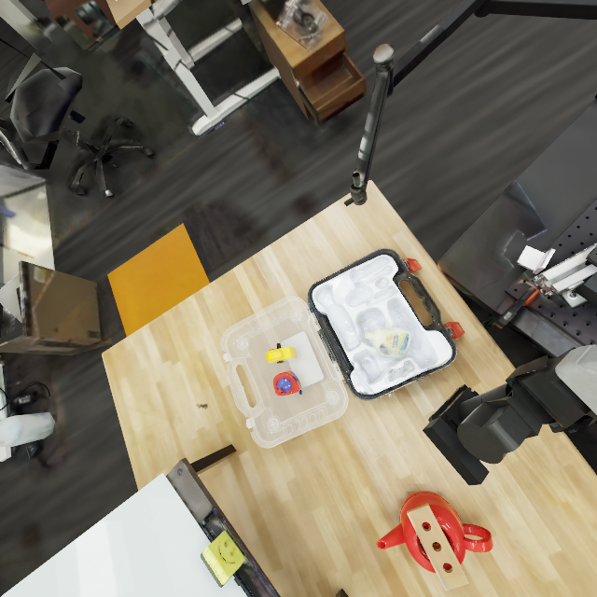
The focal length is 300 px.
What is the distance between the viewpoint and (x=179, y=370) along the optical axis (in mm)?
811

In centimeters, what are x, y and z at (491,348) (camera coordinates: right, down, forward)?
(39.4, 10.2, 62.1)

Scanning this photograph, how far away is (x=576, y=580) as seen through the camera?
51.1 centimetres

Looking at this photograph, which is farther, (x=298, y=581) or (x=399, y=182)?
(x=399, y=182)

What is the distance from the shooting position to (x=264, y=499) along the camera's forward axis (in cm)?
67.8

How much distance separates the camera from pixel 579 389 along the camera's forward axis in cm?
33.0

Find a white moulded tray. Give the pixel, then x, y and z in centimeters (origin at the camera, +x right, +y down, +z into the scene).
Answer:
(349,313), at (11.2, 3.4, 66.9)

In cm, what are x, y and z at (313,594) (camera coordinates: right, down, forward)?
(3.1, 59.6, 61.2)

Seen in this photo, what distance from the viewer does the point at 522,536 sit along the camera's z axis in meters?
0.542

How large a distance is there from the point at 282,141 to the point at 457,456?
180.4cm

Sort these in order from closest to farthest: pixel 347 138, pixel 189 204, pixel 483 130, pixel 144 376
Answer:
pixel 144 376 < pixel 483 130 < pixel 347 138 < pixel 189 204

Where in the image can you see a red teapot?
[450, 514]

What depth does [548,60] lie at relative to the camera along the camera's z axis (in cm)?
145.2

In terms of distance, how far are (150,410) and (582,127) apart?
1.222m

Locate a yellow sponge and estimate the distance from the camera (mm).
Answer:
(224, 554), 454 mm

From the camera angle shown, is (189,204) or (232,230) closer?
(232,230)

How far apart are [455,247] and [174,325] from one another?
74.0cm

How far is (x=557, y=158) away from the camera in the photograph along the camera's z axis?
65.9 cm

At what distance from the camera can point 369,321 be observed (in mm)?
678

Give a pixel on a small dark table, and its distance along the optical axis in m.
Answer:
[187,483], 0.532 m

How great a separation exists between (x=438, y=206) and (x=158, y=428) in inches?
56.89
